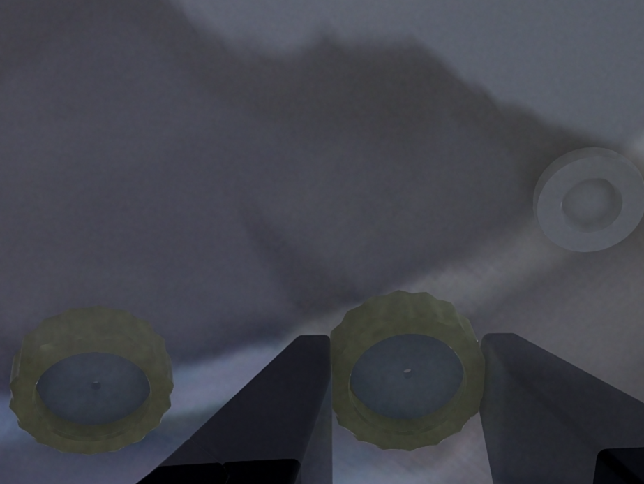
distance from camera to the spot at pixel <608, 466> (millimetres): 70
the spot at pixel <268, 469> depth (millimetres): 68
distance from camera to the spot at pixel <246, 471> (millimetres): 68
the spot at pixel <626, 448> range from camera (millimetres): 71
3D dist the spot at pixel <268, 469> to the spot at pixel <204, 473> (millimetres): 5
